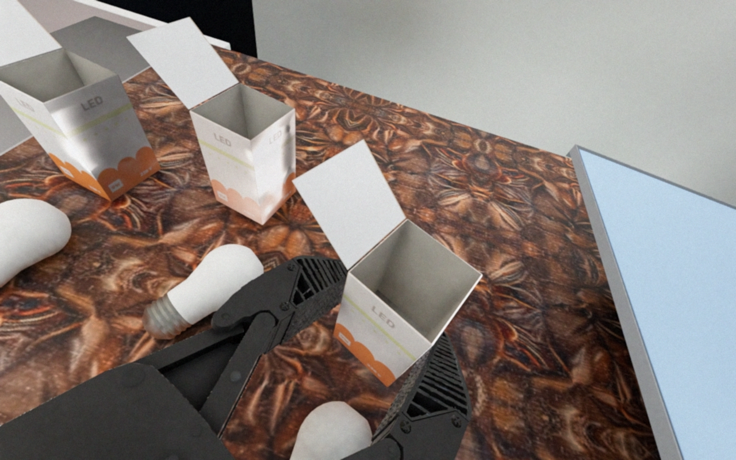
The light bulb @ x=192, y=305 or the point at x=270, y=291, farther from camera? The light bulb @ x=192, y=305.
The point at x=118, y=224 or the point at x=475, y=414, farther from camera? The point at x=118, y=224.
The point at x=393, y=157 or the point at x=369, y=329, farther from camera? The point at x=393, y=157.
